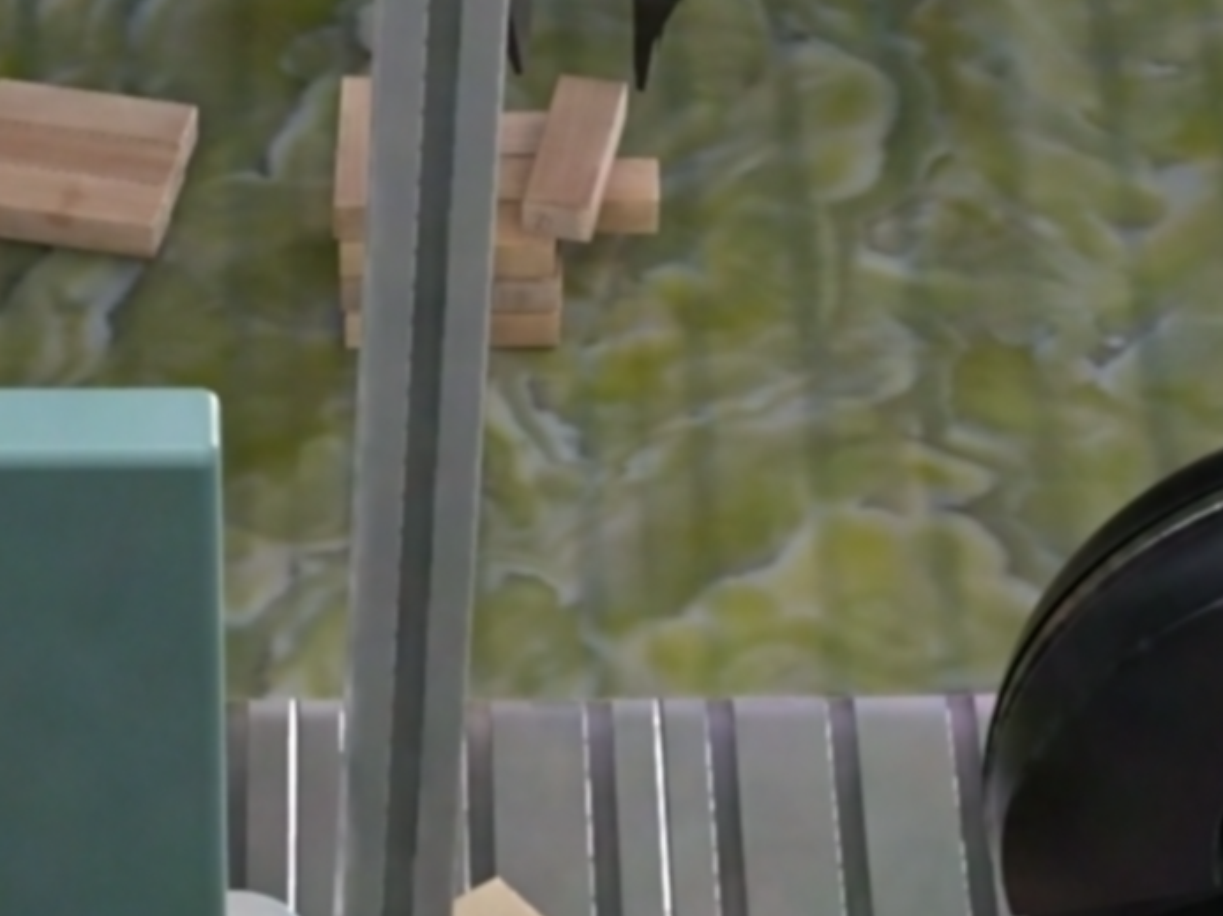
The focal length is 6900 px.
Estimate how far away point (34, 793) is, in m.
1.58
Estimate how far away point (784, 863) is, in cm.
222.0
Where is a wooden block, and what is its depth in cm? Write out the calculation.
Location: (577, 142)
Edge pixels: (538, 148), (610, 168)
Span in pixels = sqrt((610 - 538)^2 + (168 - 148)^2) = 75 px
Actual span: about 2.6 cm
Depth = focal length * actual span / span in pixels = 6900 * 2.6 / 75 = 239.2 cm
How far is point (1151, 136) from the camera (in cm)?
251.8
